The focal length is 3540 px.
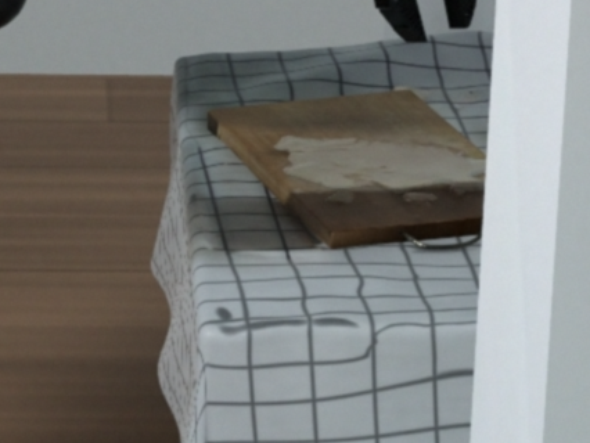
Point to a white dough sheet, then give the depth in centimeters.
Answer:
[387, 159], 303.2 centimeters

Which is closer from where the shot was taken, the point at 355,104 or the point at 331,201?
the point at 331,201

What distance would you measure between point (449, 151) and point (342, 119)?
0.411 ft

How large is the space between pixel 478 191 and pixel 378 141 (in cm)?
12.8

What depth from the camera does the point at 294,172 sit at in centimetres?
300.9

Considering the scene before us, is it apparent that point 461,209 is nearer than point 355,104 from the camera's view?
Yes

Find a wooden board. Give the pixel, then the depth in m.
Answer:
(322, 115), 3.146 m

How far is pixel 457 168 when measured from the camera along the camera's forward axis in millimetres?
3021

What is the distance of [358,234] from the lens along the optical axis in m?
2.903

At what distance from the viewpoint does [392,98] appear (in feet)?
10.473

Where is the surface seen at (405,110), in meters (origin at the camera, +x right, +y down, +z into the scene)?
(0.099, -0.100, 3.167)

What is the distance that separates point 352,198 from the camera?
2.958 m

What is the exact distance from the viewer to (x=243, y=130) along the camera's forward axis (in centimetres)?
310.4

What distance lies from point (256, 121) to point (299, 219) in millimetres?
191

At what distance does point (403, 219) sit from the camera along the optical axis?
2925 millimetres

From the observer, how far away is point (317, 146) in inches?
120.42

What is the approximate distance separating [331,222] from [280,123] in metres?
0.230

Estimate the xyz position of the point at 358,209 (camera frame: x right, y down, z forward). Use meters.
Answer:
(0.052, -0.010, 2.942)
